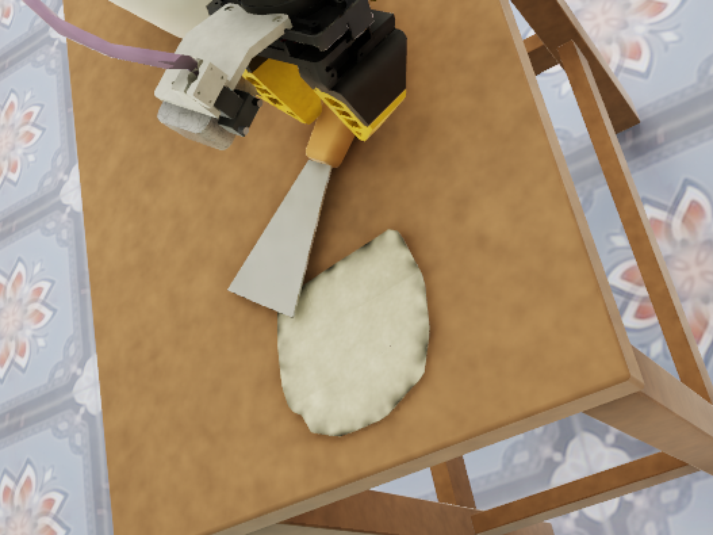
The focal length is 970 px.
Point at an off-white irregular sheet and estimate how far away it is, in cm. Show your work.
Position in the image: (348, 340)
Endpoints: (282, 389), (426, 298)
Size in the image = sqrt((426 - 282)^2 + (389 - 298)^2) = 170 px
True size: about 10.9 cm
Depth = focal length * true size / size in the image = 970 * 10.9 / 170 = 62.2 cm
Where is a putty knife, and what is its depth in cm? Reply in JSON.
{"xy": [263, 270], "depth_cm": 63.1}
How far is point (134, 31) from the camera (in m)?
0.781
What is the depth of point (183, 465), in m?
0.630
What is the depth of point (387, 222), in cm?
60.3
